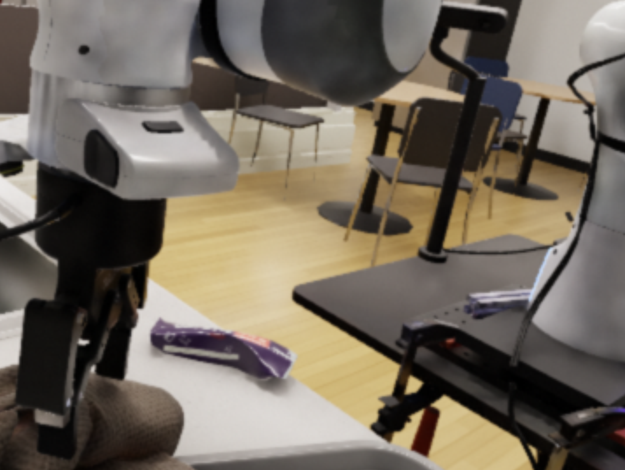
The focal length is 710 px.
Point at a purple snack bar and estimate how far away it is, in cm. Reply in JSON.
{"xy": [182, 342], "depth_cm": 68.4}
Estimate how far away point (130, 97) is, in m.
0.354
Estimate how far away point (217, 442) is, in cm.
57.1
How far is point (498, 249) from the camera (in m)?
1.263
